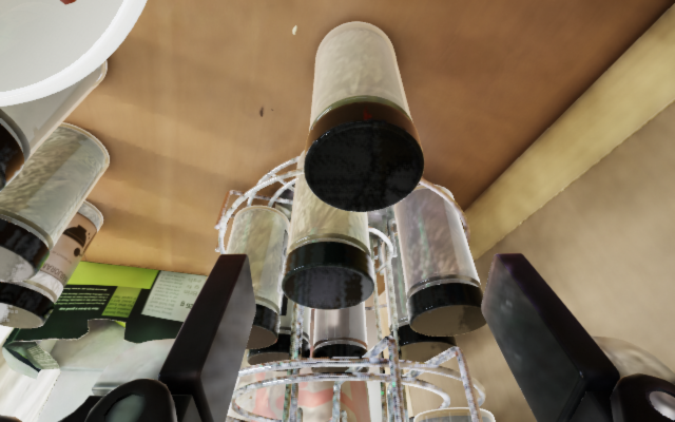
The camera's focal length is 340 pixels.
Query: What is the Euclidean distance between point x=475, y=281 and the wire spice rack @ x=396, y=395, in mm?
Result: Approximately 100 mm.
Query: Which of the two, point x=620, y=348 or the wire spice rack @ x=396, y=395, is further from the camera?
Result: That's the wire spice rack @ x=396, y=395.
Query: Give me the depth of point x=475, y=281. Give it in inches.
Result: Approximately 7.3 in.
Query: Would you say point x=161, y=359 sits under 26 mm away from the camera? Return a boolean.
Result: False
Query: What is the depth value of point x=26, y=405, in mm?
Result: About 847 mm.
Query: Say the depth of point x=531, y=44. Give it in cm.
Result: Roughly 17.7 cm.
